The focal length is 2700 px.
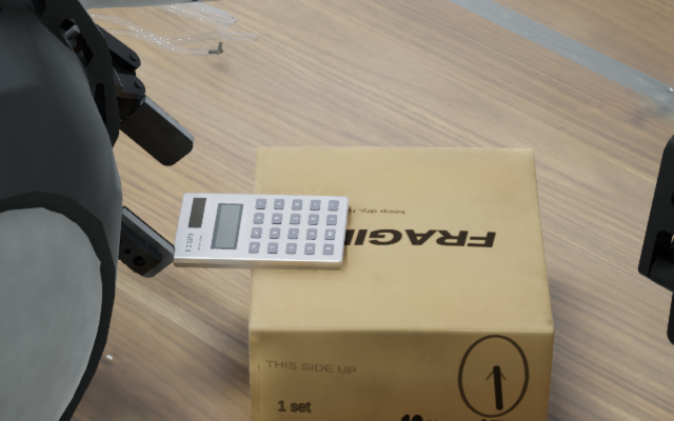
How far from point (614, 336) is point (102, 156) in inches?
38.52

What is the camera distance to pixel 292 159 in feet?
4.72

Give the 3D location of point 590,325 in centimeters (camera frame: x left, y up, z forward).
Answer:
(-13.8, -6.3, 147.3)

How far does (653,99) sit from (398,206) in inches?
11.58

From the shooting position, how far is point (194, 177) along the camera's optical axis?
1.57 metres

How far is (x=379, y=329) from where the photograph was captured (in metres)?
1.33

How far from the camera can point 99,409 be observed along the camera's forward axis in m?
1.41

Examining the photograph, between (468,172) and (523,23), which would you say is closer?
(468,172)

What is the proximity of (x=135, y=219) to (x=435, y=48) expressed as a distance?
1.322 ft

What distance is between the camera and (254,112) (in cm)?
162.0

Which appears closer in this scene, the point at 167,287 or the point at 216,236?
the point at 216,236

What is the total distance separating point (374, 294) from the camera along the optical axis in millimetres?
1349

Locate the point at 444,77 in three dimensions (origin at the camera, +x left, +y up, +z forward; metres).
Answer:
(-0.066, 0.082, 1.654)

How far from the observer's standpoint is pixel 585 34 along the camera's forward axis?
1.70m

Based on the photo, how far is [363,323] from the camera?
1333 mm

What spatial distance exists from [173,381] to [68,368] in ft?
3.04

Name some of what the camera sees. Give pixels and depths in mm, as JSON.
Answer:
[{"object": "calculator", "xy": [239, 237], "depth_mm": 1377}, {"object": "clear glasses", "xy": [185, 11], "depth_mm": 1642}]

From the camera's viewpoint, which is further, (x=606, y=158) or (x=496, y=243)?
(x=606, y=158)
